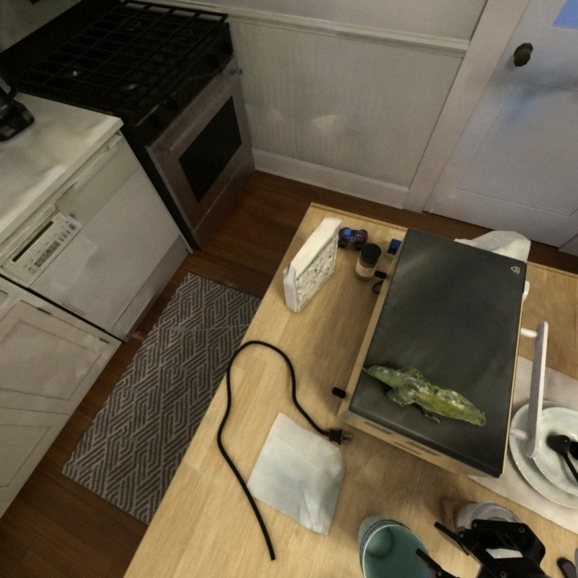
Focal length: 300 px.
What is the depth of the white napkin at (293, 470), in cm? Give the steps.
True size ≈ 16.2 cm
Edges: (261, 451), (337, 496)
Size in pixels = sqrt((337 - 261)^2 + (496 - 451)^2) = 88 px
Depth = focal length * true size / size in pixels = 300 * 16.2 / 88 = 55.2 cm
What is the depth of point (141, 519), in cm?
127.6
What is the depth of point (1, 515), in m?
1.248
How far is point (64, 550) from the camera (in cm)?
124.6
